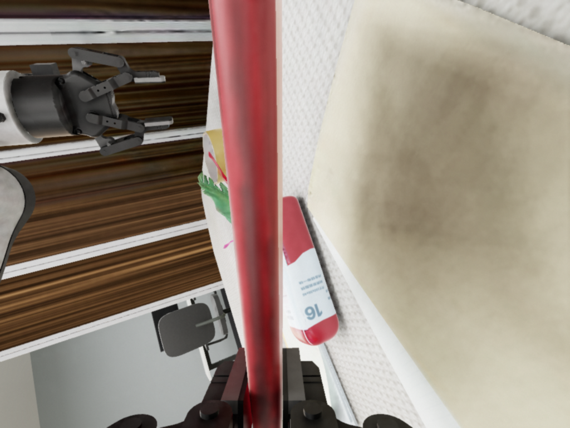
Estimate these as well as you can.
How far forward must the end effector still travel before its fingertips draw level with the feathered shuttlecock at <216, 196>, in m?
0.346 metres

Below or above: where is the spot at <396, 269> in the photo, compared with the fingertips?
above

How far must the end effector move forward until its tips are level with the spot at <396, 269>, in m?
0.097 metres

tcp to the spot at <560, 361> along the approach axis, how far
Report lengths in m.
0.014 metres

